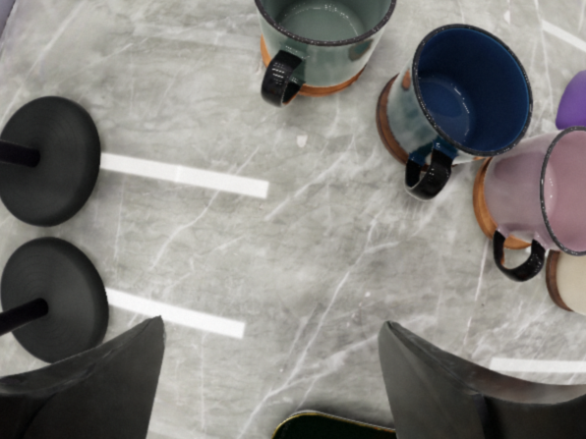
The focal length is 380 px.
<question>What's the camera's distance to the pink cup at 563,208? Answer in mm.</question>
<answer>271 millimeters</answer>
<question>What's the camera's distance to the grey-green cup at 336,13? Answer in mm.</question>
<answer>279 millimeters</answer>
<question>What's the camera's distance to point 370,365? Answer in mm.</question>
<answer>303 millimeters</answer>
